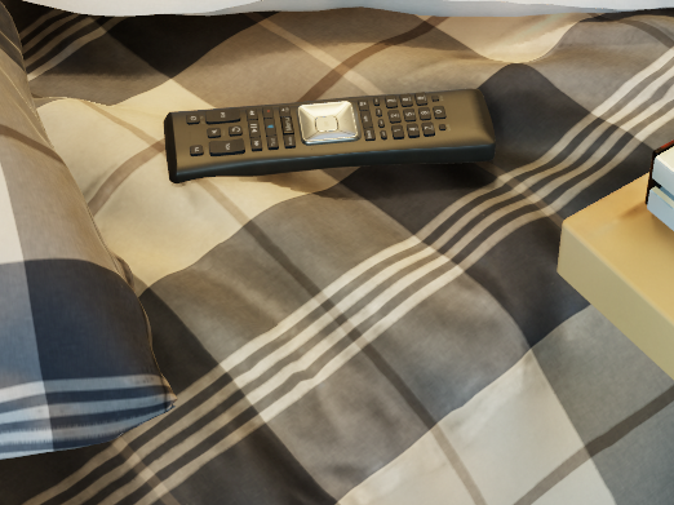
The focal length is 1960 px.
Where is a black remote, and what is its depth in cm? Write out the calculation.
Pixel: (293, 141)
Endpoints: (165, 147), (491, 123)
Size in the image = √((491 - 165)² + (147 - 123)²) = 327 px
Actual size ≈ 19.1 cm
Distance from the camera = focal length · actual size / size in the image = 1960 · 19.1 / 327 = 114.5 cm
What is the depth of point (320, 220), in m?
1.12
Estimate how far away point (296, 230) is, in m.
1.11
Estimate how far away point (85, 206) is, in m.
1.02
